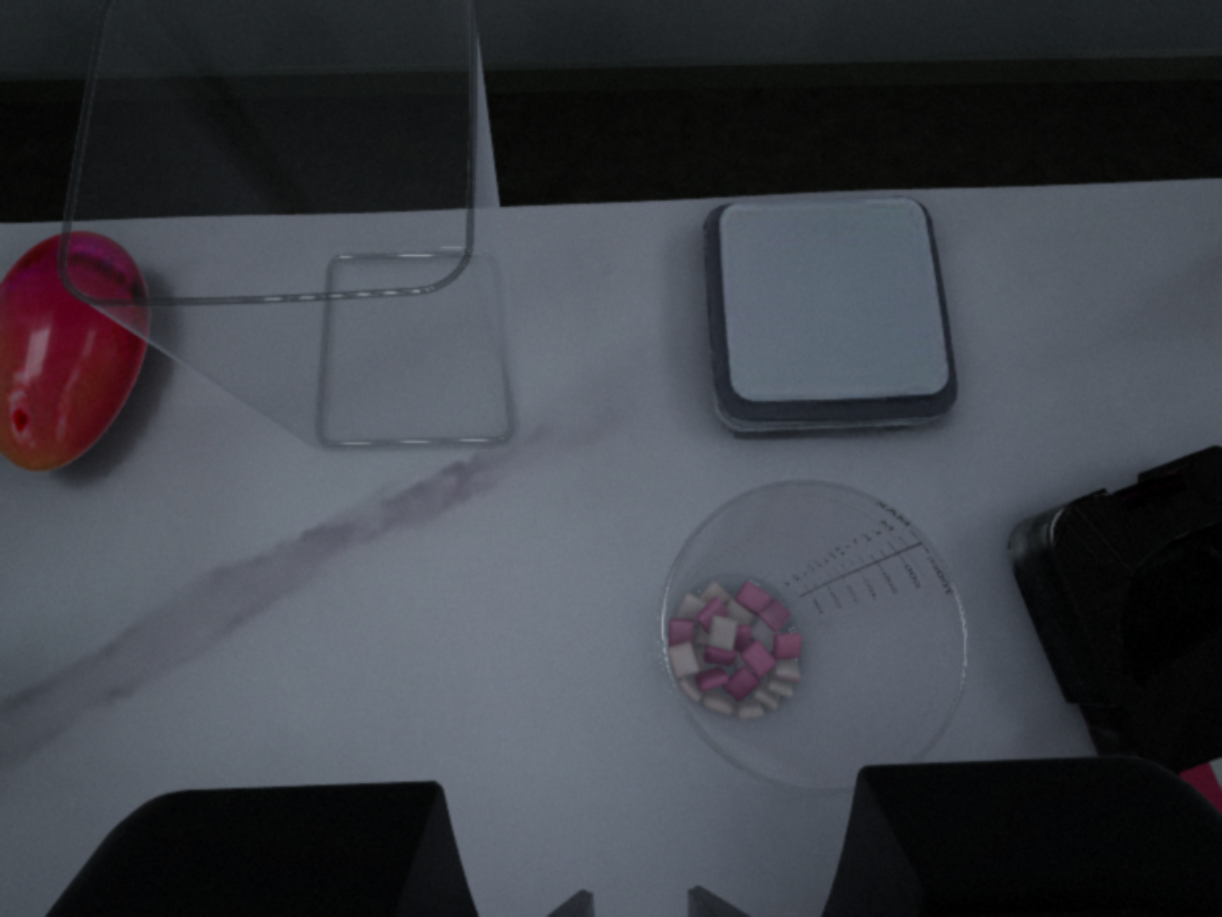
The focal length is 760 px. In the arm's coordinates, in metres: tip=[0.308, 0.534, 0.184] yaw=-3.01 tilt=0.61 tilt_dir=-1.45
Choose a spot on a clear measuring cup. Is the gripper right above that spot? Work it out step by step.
Clear measuring cup: pixel (840, 723)
Going straight down, the gripper lands at: (626, 767)
Gap right in the picture ≈ 0.077 m
Gap up in the picture ≈ 0.022 m
Picture right, in the arm's axes = (cos(yaw), sin(yaw)) = (cos(-3.01), sin(-3.01)) = (-0.991, -0.131)
Picture up, in the arm's axes = (-sin(yaw), cos(yaw)) = (0.131, -0.991)
Move = gap right × picture right + gap up × picture up = 0.077 × (-0.991, -0.131) + 0.022 × (0.131, -0.991) = (-0.073, -0.032) m
Goal = tip + move = (0.308, 0.534) + (-0.073, -0.032) = (0.235, 0.502) m
Distance to move = √((-0.073)² + (-0.032)²) = 0.080 m
Lined up (within 0.02 m)? 0.080 ≥ 0.02, so no
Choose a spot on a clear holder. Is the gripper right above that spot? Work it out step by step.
Clear holder: pixel (374, 220)
Going straight down, the gripper lands at: (626, 767)
Gap right in the picture ≈ -0.118 m
Gap up in the picture ≈ 0.269 m
Picture right, in the arm's axes = (cos(yaw), sin(yaw)) = (cos(-3.01), sin(-3.01)) = (-0.991, -0.131)
Picture up, in the arm's axes = (-sin(yaw), cos(yaw)) = (0.131, -0.991)
Move = gap right × picture right + gap up × picture up = -0.118 × (-0.991, -0.131) + 0.269 × (0.131, -0.991) = (0.152, -0.251) m
Goal = tip + move = (0.308, 0.534) + (0.152, -0.251) = (0.460, 0.283) m
Distance to move = √(0.152² + (-0.251)²) = 0.293 m
Lined up (within 0.02 m)? 0.293 ≥ 0.02, so no
